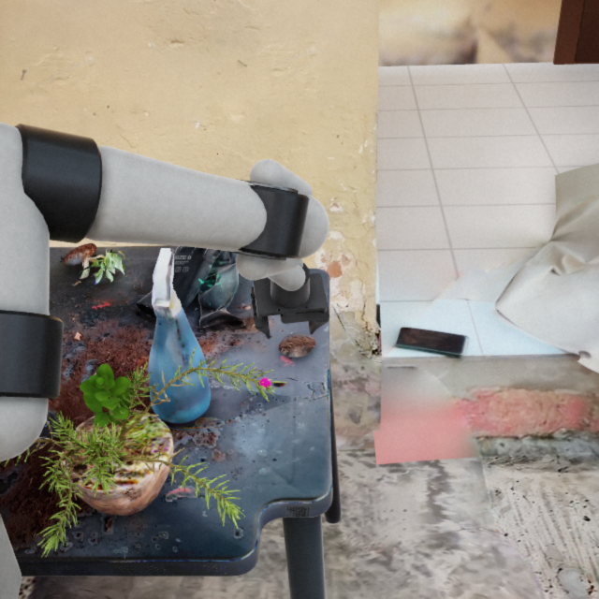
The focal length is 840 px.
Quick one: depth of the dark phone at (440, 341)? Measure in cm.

200 cm

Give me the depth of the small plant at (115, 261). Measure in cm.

147 cm

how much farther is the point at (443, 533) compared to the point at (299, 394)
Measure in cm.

65 cm

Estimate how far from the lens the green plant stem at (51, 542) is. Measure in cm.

88 cm

